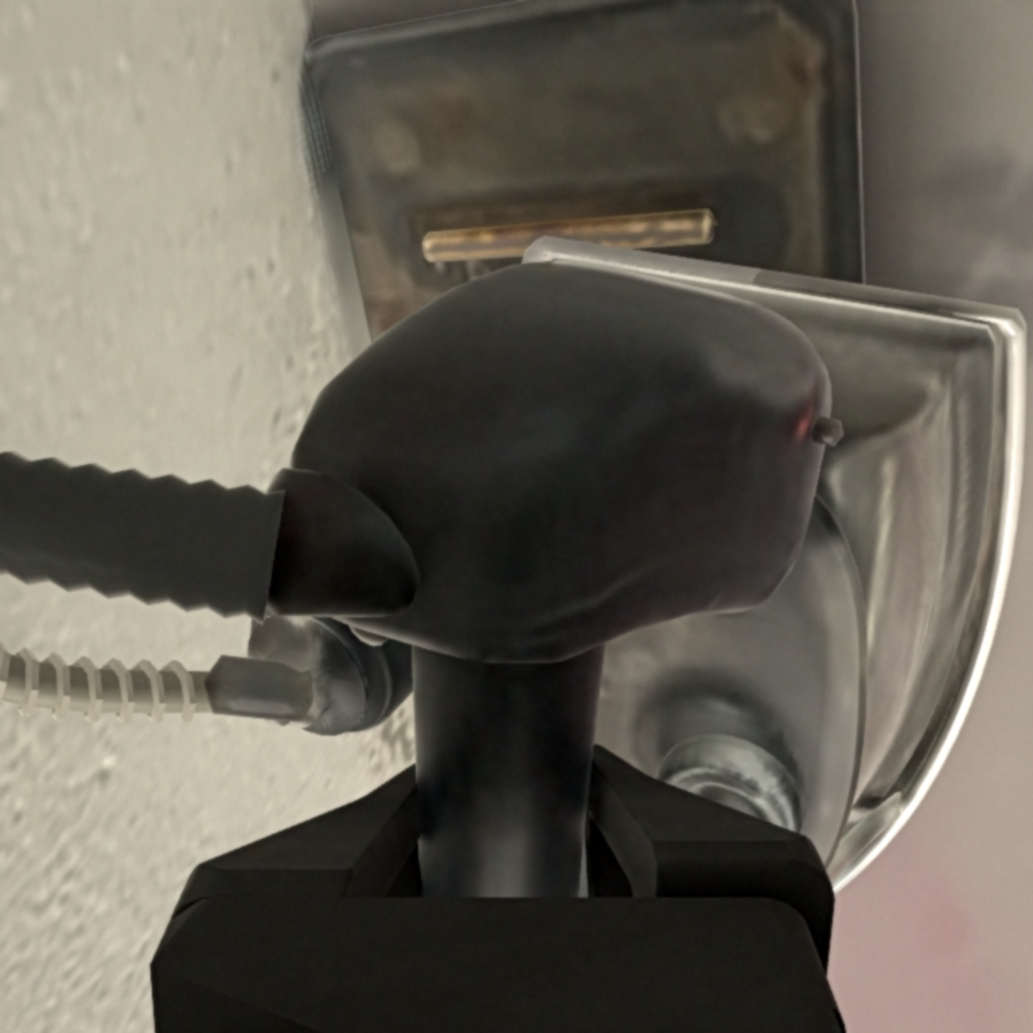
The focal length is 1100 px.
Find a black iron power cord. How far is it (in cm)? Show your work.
Pixel: (93, 548)
Edges: (124, 595), (142, 473)
Span in the image = sqrt((142 - 124)**2 + (595 - 473)**2) = 123 px
Real span ~ 1.5 cm
Depth = focal length * real span / span in the image = 1100 * 1.5 / 123 = 13.4 cm
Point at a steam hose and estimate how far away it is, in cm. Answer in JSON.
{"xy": [73, 683], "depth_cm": 17.0}
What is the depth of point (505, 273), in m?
0.168
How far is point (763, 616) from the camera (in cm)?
20.4
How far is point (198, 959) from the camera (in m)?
0.114
